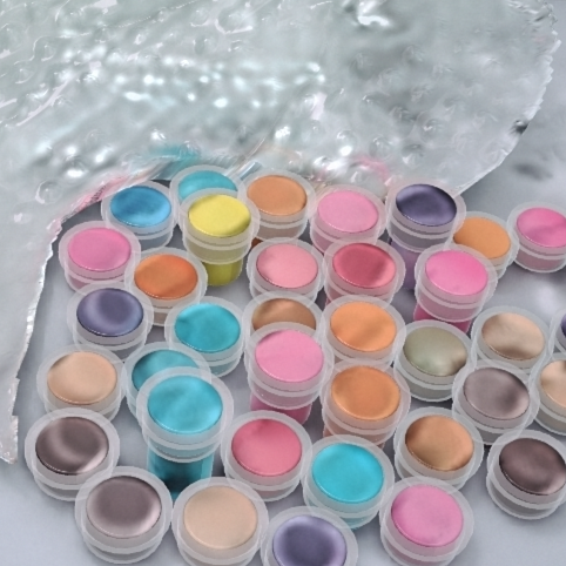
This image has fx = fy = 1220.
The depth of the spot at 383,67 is 41.1 centimeters.
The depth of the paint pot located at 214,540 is 30.8 centimeters.
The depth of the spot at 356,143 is 40.8 centimeters.
